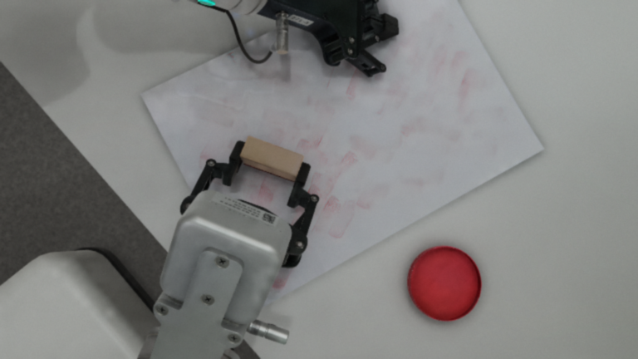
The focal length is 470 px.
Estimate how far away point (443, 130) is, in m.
0.429
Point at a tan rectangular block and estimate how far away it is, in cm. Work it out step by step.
Position in the image: (281, 161)
Edge pixels: (242, 148), (299, 169)
Span in the image = √((299 − 242)² + (169 − 148)²) = 61 px
Physical span ≈ 4.5 cm
Depth = focal length × physical span / span in the image = 470 × 4.5 / 61 = 34.7 cm
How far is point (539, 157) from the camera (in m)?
0.437
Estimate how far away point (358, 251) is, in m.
0.409
